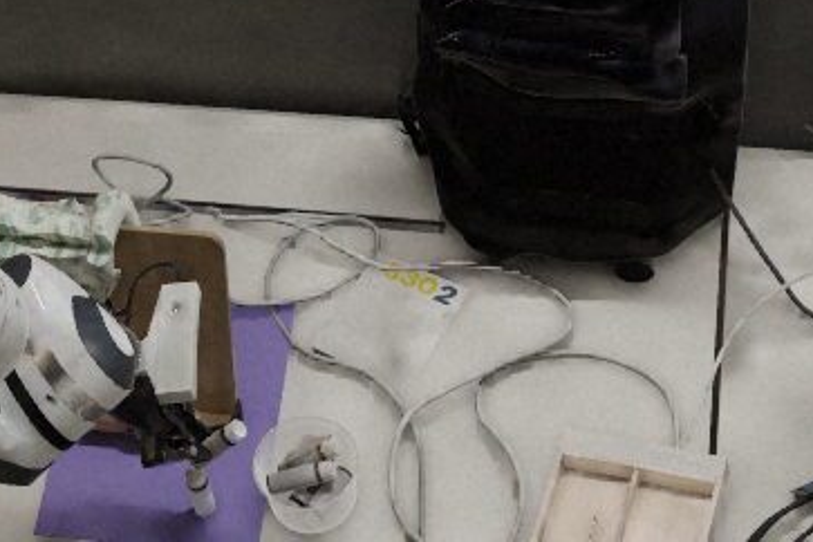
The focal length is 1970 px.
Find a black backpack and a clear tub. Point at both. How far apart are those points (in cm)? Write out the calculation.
Black backpack: pixel (520, 34), depth ≈ 214.7 cm
Clear tub: pixel (276, 453), depth ≈ 221.8 cm
Difference in the image plane ≈ 54.0 cm
Depth difference = 221.8 - 214.7 = 7.1 cm
Total distance = √(difference in the image plane² + depth difference²) = √(54.0² + 7.1²) = 54.5 cm
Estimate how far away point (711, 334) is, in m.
2.293
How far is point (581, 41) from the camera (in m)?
2.131
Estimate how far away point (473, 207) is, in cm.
238.1
